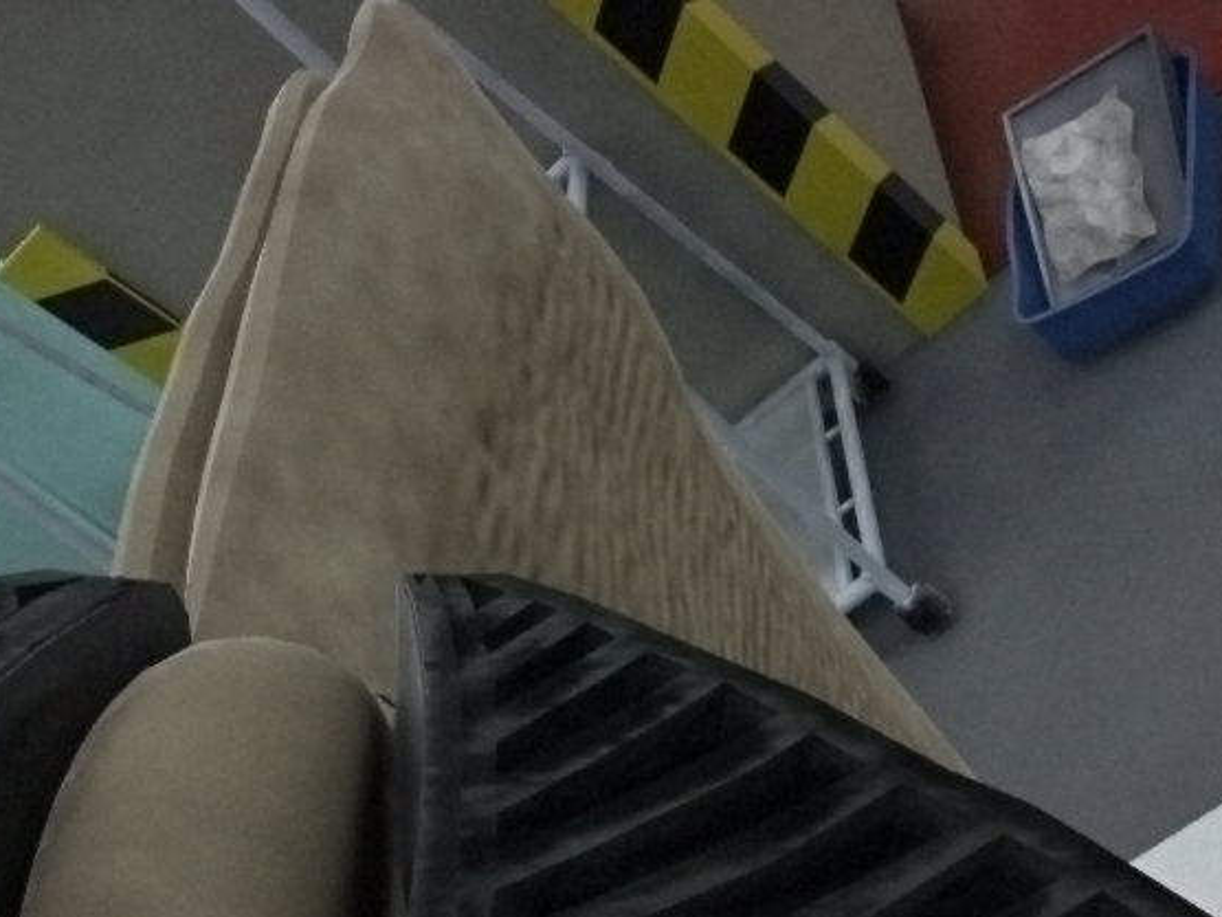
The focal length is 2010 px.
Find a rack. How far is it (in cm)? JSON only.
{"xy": [816, 515], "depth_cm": 186.3}
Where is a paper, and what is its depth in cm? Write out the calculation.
Position in the image: (1100, 181)
Opposite edges: (1035, 199), (1142, 168)
Apparent size = √((1142 − 1035)² + (199 − 168)²) = 111 px
Real size ≈ 10.7 cm
Depth = focal length × real size / apparent size = 2010 × 10.7 / 111 = 193.8 cm
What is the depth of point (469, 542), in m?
0.117
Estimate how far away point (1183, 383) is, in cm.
185.4
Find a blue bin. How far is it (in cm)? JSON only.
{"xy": [1190, 260], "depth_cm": 185.6}
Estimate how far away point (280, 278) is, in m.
0.113
